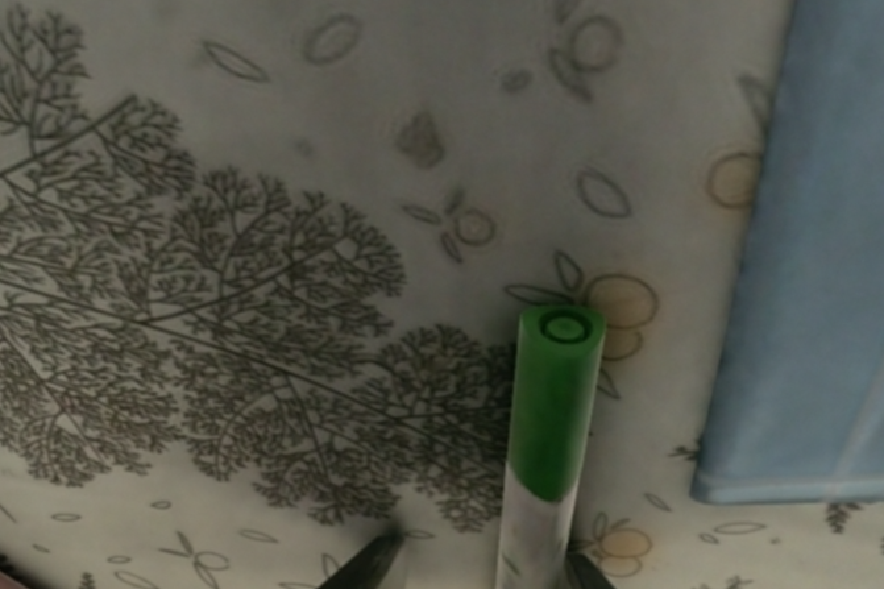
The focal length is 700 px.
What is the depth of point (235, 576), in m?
0.151
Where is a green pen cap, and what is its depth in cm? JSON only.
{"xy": [569, 359], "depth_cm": 9.3}
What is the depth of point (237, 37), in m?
0.082
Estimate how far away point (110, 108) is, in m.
0.088
